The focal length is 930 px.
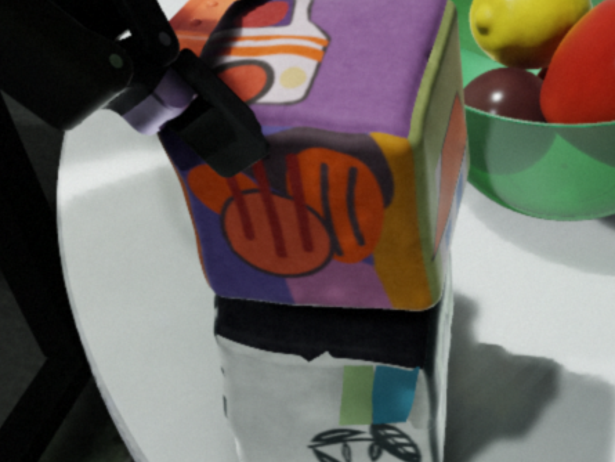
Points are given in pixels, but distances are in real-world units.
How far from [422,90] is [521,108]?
0.205 meters

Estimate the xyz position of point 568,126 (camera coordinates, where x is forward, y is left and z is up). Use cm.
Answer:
(38.0, -10.5, 4.2)

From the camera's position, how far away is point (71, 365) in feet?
4.215

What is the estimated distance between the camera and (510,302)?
429 millimetres

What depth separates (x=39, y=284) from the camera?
117.7 centimetres

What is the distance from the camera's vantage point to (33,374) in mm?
1446

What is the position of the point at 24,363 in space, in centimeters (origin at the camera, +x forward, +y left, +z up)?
(146.6, 44.7, -20.8)

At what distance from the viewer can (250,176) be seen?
0.890ft

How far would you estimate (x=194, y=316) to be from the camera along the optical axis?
452mm

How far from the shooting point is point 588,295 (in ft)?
1.397

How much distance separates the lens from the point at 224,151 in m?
0.266

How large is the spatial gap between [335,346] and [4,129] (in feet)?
2.716

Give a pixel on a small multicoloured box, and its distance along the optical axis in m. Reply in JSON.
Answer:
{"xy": [366, 186], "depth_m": 0.260}

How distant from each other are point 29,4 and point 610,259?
0.310m

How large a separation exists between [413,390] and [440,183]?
7.6 centimetres
